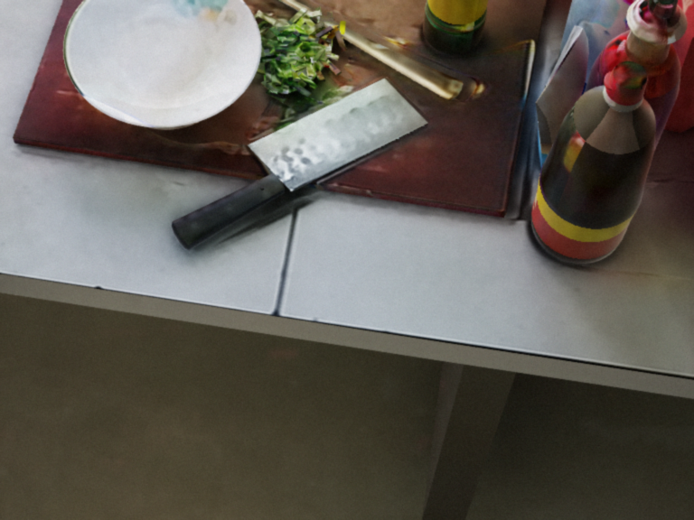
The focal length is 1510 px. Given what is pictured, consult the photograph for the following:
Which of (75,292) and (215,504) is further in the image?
(215,504)

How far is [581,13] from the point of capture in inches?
61.05

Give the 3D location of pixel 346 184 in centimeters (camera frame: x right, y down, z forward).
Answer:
(0.0, -7.9, 157.3)

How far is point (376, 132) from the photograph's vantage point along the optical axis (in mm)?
1603

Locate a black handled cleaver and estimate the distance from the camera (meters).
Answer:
[379, 104], 1.620 meters

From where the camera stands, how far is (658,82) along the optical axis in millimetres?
1480

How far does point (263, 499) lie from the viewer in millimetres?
2213

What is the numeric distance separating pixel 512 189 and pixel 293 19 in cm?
30.7

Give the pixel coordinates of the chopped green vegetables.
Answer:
[302,54]

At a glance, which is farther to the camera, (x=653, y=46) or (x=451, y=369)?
(x=451, y=369)

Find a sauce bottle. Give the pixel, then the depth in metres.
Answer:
[588,210], 1.456 metres

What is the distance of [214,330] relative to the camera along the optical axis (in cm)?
234.1

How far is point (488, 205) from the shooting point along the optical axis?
5.147 ft

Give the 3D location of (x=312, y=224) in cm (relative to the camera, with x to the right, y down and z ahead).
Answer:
(-3.6, -3.7, 156.3)

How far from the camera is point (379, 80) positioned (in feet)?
5.365

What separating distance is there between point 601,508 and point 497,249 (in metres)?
0.802

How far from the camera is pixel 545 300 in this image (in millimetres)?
1533

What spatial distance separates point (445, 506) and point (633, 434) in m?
0.340

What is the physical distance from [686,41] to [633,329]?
29.3cm

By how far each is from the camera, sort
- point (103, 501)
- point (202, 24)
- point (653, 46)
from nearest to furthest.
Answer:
point (653, 46) < point (202, 24) < point (103, 501)
